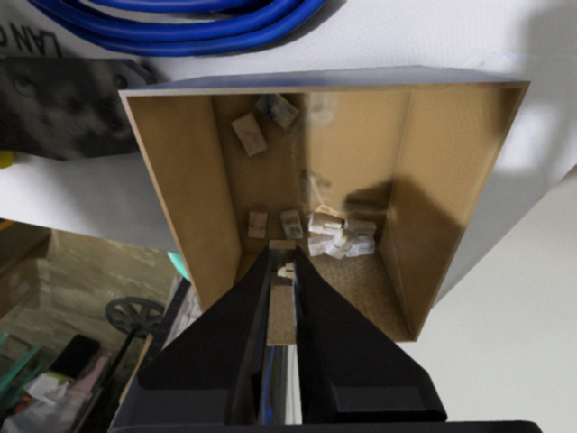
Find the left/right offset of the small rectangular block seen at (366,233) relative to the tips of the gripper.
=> Right 0.060 m.
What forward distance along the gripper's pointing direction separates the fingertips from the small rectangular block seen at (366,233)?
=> About 0.050 m.
